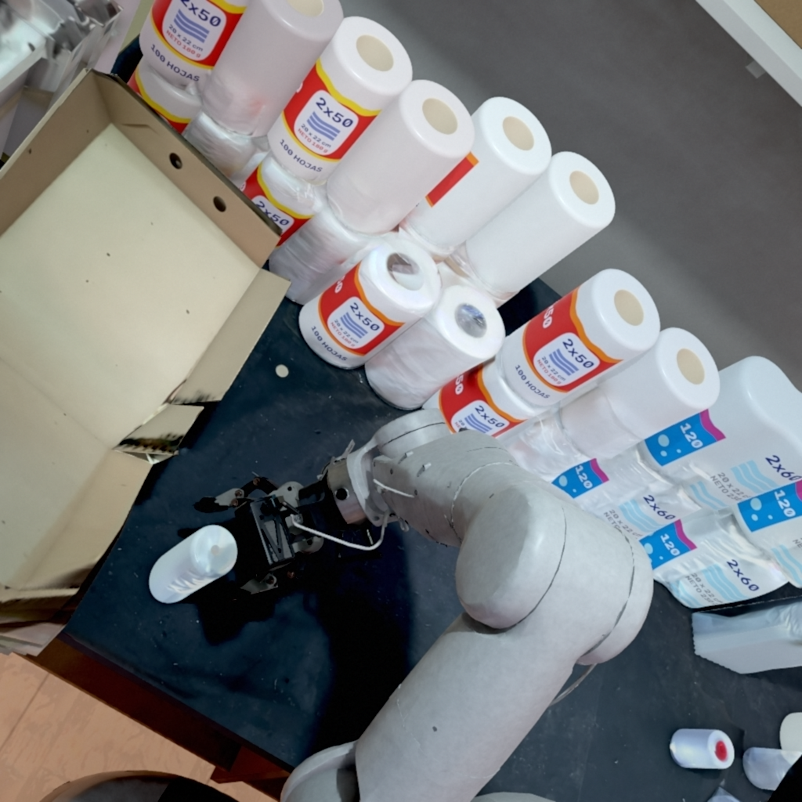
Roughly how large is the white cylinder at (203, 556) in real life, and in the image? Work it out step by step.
True size ≈ 11.3 cm
Opposite edges: (150, 588), (234, 539)
Apparent size = √((234 − 150)² + (588 − 539)²) = 97 px
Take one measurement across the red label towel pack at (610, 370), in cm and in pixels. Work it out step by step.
True size ≈ 21.0 cm
Opposite edges: (560, 299), (655, 433)
Apparent size = √((655 − 560)² + (433 − 299)²) = 164 px
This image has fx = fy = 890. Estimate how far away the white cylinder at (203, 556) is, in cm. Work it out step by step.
Distance from the camera = focal length × true size / apparent size = 890 × 11.3 / 97 = 103.7 cm
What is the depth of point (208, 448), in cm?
109.9
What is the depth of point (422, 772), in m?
0.62
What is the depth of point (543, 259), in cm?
115.0
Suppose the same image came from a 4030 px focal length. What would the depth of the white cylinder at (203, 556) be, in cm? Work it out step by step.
Distance from the camera = focal length × true size / apparent size = 4030 × 11.3 / 97 = 469.5 cm
